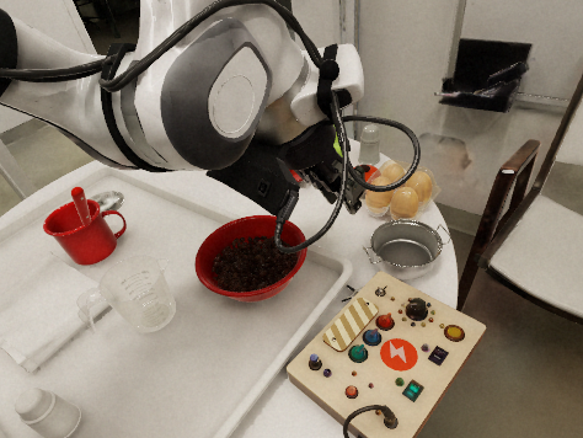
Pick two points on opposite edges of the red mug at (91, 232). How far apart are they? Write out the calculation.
Physical size ≈ 11.3 cm
Edges: (64, 204), (111, 252)
Size in the image = √((111 − 64)² + (252 − 204)²) = 67 px
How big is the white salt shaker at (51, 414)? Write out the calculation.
Physical size ≈ 7.7 cm
Edges: (23, 392), (74, 432)
Size in the image = √((74 − 23)² + (432 − 392)²) = 65 px
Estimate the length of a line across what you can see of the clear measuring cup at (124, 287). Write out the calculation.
Physical size ≈ 8.6 cm
Edges: (123, 259), (127, 322)
Size in the image = √((127 − 123)² + (322 − 259)²) = 63 px
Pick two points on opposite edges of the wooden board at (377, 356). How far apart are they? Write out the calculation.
Physical size ≈ 15.0 cm
Edges: (327, 323), (441, 398)
Size in the image = √((441 − 327)² + (398 − 323)²) = 136 px
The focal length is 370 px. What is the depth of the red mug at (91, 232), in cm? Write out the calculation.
Distance from the camera = focal length × physical size ÷ size in the image = 370 × 11.3 ÷ 67 = 62.4 cm
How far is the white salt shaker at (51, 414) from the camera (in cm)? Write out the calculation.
Distance from the camera = focal length × physical size ÷ size in the image = 370 × 7.7 ÷ 65 = 43.8 cm
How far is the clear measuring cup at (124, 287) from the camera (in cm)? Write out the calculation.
Distance from the camera = focal length × physical size ÷ size in the image = 370 × 8.6 ÷ 63 = 50.5 cm
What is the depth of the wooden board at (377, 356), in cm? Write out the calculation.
Distance from the camera = focal length × physical size ÷ size in the image = 370 × 15.0 ÷ 136 = 40.8 cm
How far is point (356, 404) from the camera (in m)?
0.395
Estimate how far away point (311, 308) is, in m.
0.519
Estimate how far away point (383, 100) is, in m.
1.463
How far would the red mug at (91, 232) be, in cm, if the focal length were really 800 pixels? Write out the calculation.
Distance from the camera = focal length × physical size ÷ size in the image = 800 × 11.3 ÷ 67 = 134.9 cm
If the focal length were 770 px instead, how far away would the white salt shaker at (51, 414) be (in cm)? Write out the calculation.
Distance from the camera = focal length × physical size ÷ size in the image = 770 × 7.7 ÷ 65 = 91.2 cm
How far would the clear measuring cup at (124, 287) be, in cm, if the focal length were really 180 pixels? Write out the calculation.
Distance from the camera = focal length × physical size ÷ size in the image = 180 × 8.6 ÷ 63 = 24.6 cm
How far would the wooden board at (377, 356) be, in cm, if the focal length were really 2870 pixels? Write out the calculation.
Distance from the camera = focal length × physical size ÷ size in the image = 2870 × 15.0 ÷ 136 = 316.5 cm
